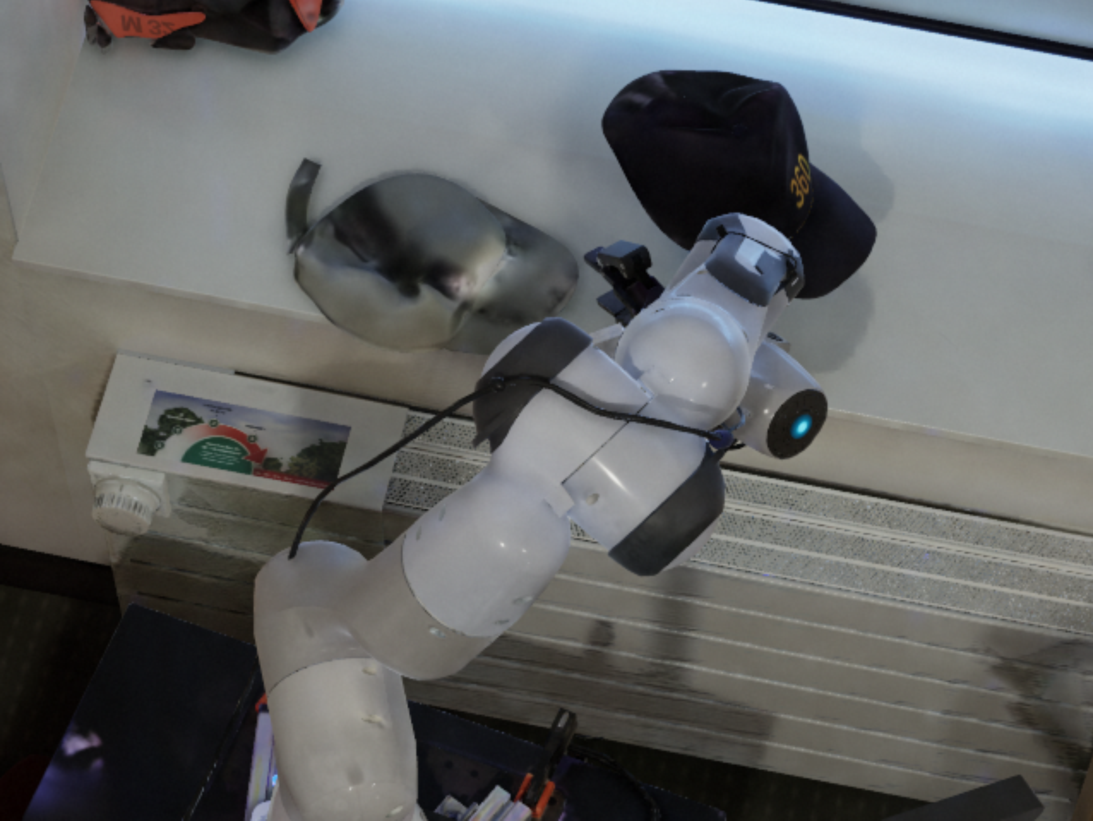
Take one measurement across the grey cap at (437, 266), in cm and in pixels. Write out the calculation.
True size: about 28.7 cm
Edge pixels: (286, 246), (576, 285)
Size in the image = sqrt((576 - 286)^2 + (285 - 246)^2) = 293 px
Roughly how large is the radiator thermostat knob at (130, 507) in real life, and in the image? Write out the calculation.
True size: about 6.2 cm
Edge pixels: (94, 501), (155, 512)
Size in the image = sqrt((155 - 94)^2 + (512 - 501)^2) = 62 px
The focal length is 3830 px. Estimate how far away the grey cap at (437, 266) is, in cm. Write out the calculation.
Distance = focal length * true size / size in the image = 3830 * 28.7 / 293 = 375.2 cm
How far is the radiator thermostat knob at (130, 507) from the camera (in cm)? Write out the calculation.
Distance = focal length * true size / size in the image = 3830 * 6.2 / 62 = 383.0 cm
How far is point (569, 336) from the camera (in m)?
2.934
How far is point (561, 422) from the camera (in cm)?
291.3
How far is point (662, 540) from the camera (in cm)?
292.0
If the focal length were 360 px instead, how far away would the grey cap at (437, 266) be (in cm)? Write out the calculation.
Distance = focal length * true size / size in the image = 360 * 28.7 / 293 = 35.3 cm
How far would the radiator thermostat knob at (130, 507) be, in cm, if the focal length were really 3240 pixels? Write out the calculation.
Distance = focal length * true size / size in the image = 3240 * 6.2 / 62 = 324.0 cm
